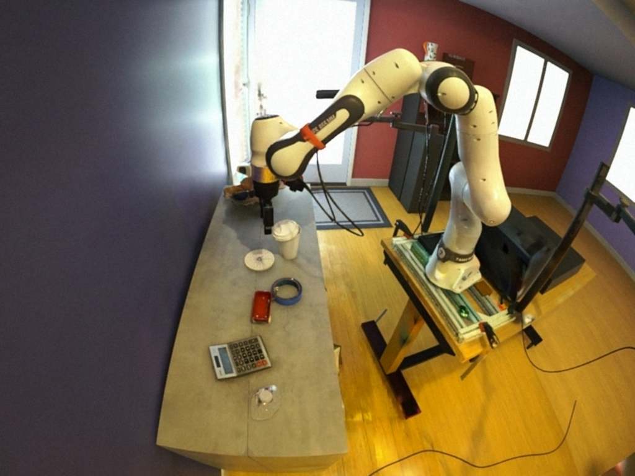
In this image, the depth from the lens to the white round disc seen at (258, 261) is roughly 93.8cm.
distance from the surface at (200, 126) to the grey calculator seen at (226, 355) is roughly 89.4cm
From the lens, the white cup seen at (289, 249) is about 93.1cm away.
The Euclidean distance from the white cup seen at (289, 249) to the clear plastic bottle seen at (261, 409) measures 52.6cm.
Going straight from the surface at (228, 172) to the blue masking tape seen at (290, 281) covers 107.4cm.
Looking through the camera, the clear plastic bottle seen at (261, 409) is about 54.1cm away.
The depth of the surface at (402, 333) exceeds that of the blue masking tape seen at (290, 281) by 22.5cm.
